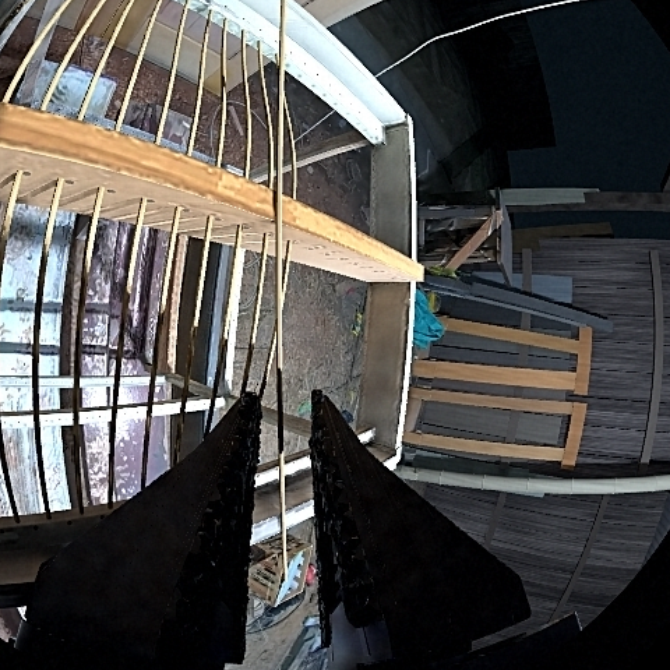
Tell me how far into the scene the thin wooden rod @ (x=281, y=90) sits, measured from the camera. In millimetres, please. Roughly 73 mm.
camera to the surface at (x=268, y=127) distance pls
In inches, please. 3.7 in.
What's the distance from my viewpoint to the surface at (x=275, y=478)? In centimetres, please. Its depth is about 12.3 cm.
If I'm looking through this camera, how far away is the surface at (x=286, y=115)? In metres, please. It's 0.105 m away.
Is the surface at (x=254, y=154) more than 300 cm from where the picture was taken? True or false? false
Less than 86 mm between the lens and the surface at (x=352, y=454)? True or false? true
